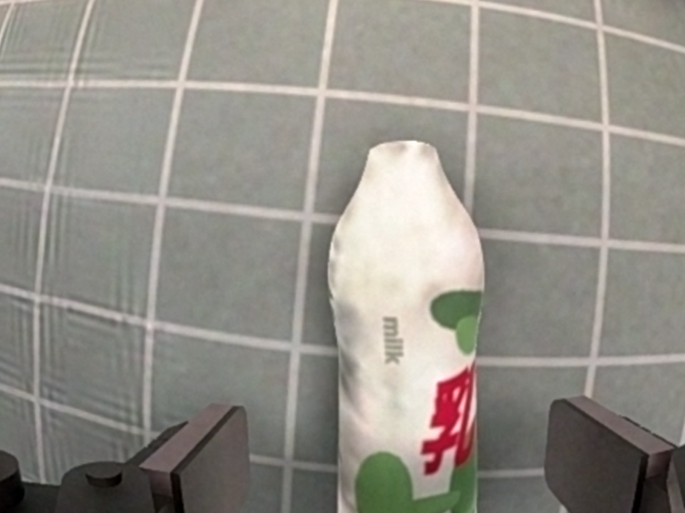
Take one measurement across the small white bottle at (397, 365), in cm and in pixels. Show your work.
Actual span ≈ 3.3 cm
Endpoints: (338, 365), (475, 365)
Apparent span = 475 − 338 = 137 px
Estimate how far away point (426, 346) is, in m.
0.096
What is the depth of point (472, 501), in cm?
9.8
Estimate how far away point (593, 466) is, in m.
0.066
